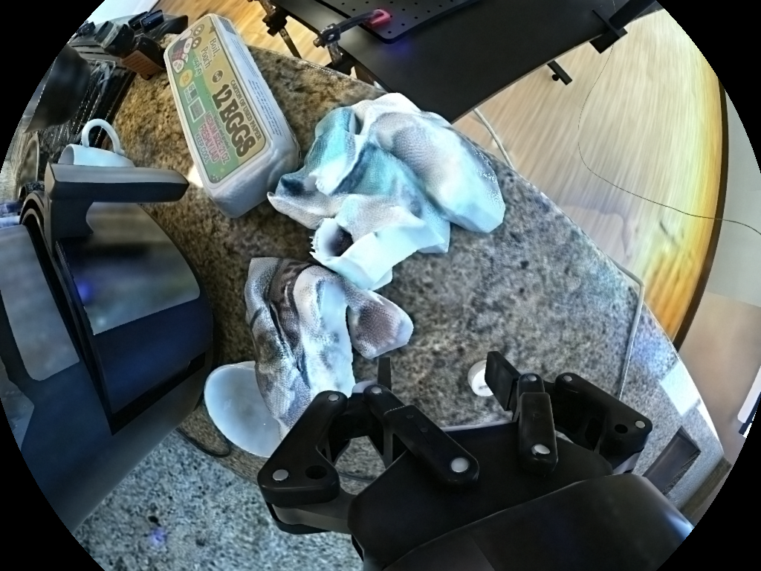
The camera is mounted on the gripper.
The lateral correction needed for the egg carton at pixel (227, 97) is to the left.
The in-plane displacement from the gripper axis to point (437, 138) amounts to 0.4 inches to the right and 6.5 inches up.
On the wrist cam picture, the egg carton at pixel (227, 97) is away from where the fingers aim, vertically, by 8.9 inches up.
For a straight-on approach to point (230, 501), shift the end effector 11.1 inches to the left and 12.5 inches down.
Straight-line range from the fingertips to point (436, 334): 5.2 inches.
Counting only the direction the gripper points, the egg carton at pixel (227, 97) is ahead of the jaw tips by 2.4 inches.
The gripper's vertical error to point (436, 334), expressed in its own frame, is 0.9 inches down.
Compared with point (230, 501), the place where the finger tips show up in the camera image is higher.
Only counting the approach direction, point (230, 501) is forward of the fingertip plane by 3.3 inches.
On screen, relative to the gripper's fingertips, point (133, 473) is lower.
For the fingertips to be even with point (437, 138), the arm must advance 2.7 inches.
